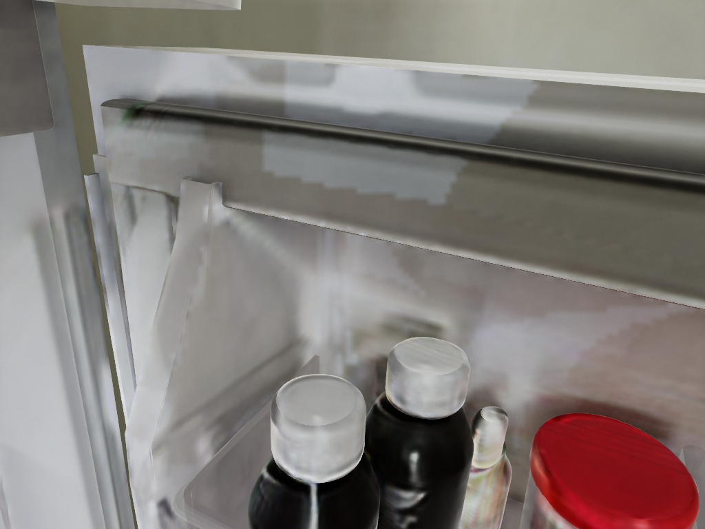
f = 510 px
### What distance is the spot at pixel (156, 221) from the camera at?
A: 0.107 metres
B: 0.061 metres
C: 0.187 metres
C: 0.187 metres

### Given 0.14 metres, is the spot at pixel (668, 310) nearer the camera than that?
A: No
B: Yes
A: No

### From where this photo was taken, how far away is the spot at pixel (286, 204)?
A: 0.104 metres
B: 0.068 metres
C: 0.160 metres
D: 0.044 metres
C: 0.160 metres

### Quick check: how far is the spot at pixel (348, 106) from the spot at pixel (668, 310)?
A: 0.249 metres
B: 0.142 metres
B: 0.142 metres

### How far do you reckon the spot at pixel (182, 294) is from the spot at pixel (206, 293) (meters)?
0.008 metres

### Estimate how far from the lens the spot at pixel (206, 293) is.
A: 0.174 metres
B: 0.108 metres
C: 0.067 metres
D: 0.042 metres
A: 0.174 metres

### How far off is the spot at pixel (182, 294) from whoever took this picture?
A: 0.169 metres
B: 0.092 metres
A: 0.169 metres

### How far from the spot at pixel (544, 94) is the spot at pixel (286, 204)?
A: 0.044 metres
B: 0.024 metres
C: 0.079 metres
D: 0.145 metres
C: 0.079 metres

